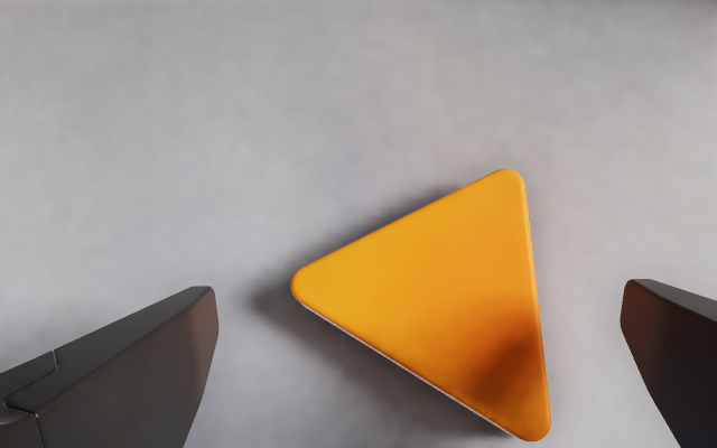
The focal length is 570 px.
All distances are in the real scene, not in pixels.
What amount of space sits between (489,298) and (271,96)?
3.11 inches

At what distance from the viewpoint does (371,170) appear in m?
0.149

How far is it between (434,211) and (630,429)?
0.066 meters

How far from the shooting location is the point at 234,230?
0.146m

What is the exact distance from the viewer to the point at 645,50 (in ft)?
0.504

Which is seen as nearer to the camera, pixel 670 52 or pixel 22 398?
pixel 22 398

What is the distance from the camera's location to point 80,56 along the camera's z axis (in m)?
0.163

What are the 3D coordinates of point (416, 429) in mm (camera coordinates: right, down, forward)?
(13, 47, 131)

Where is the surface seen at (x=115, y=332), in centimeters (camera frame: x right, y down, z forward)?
(-3.6, 1.6, 8.4)

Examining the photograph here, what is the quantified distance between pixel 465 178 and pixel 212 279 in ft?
0.225

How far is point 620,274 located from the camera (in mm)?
138

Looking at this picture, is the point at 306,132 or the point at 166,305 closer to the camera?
the point at 166,305

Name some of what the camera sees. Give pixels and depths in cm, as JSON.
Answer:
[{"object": "orange triangular block", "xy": [404, 277], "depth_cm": 12.6}]

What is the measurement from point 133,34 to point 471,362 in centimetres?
12.8

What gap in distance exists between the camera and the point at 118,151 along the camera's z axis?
0.505 feet

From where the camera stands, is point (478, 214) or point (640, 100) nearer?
point (478, 214)

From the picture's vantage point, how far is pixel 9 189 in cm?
15.3

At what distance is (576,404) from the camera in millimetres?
131
